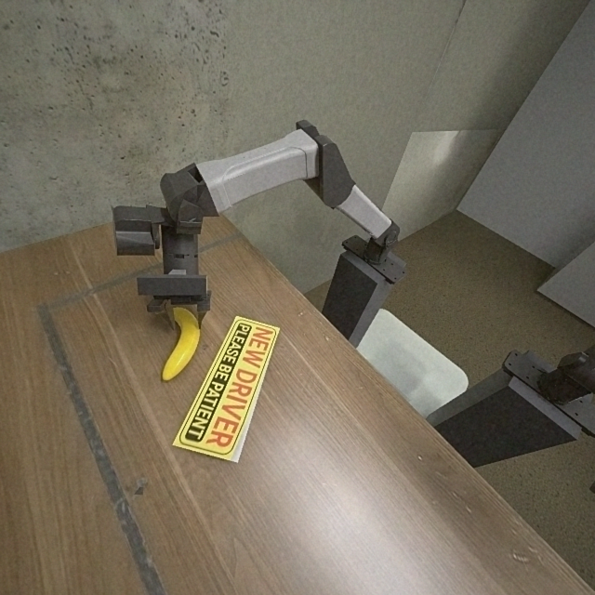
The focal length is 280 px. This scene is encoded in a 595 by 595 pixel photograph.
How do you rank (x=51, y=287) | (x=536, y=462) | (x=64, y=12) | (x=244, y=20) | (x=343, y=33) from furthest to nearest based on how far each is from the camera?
(x=536, y=462) > (x=343, y=33) > (x=244, y=20) > (x=51, y=287) > (x=64, y=12)

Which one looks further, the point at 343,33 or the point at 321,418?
the point at 343,33

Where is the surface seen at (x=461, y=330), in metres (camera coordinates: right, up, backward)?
(1.055, -0.212, -1.798)

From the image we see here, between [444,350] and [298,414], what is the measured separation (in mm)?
1472

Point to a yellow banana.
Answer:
[192,335]

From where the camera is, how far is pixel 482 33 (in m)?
1.25

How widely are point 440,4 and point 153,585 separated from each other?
1707mm

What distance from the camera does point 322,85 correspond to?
2.994ft

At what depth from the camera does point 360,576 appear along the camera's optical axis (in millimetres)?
381

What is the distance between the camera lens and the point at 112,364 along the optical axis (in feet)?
1.71

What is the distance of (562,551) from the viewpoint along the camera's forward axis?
1.13 m

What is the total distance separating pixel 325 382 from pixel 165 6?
32.43 inches

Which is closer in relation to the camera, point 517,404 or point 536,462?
point 517,404

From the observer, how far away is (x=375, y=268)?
0.78 m

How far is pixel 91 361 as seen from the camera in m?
0.52

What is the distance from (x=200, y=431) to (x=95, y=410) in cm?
18.1

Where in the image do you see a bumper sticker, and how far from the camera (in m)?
[250, 341], 0.584 m

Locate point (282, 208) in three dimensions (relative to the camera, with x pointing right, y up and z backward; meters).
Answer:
(-0.064, 0.372, -1.172)

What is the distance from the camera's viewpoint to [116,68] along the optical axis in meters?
0.58
